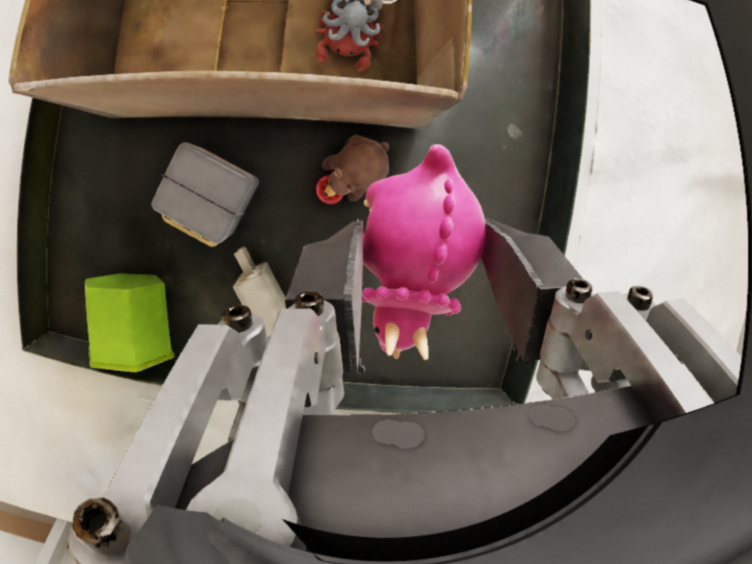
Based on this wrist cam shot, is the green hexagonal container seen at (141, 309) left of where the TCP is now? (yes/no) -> yes
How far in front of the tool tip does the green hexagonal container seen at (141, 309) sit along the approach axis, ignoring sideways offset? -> 26 millimetres
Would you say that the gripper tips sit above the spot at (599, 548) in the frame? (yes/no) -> yes
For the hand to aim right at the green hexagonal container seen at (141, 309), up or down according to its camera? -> down
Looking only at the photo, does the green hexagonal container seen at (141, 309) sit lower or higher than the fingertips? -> lower
